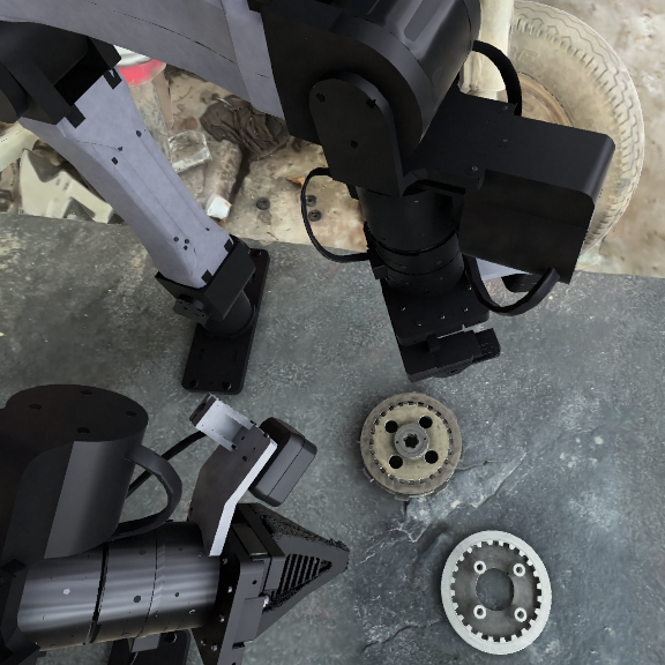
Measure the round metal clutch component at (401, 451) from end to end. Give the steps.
True size: about 11.0 cm
Edges: (375, 478), (446, 407)
Apparent size = sqrt((446 - 375)^2 + (478 - 407)^2) = 100 px
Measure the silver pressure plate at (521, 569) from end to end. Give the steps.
True size: about 10.9 cm
Edges: (457, 631), (535, 553)
Apparent size = sqrt((535 - 457)^2 + (631 - 553)^2) = 110 px
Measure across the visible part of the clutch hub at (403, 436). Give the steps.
True size: about 8.6 cm
Edges: (384, 412), (434, 473)
Apparent size = sqrt((434 - 384)^2 + (473 - 412)^2) = 79 px
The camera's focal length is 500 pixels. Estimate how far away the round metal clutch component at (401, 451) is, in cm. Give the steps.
Depth = focal length * true size / apparent size = 500 * 11.0 / 100 = 55.0 cm
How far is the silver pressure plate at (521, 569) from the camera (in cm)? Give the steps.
Depth = focal length * true size / apparent size = 500 * 10.9 / 110 = 49.5 cm
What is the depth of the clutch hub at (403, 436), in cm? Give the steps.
Depth = focal length * true size / apparent size = 500 * 8.6 / 79 = 54.4 cm
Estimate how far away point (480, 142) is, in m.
0.226
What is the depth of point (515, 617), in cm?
47.8
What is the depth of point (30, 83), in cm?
29.0
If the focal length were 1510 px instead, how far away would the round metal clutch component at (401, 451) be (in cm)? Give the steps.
Depth = focal length * true size / apparent size = 1510 * 11.0 / 100 = 166.1 cm
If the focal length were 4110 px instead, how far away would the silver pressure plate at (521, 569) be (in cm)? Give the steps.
Depth = focal length * true size / apparent size = 4110 * 10.9 / 110 = 407.3 cm
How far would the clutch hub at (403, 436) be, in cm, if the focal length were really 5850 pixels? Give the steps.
Depth = focal length * true size / apparent size = 5850 * 8.6 / 79 = 636.8 cm
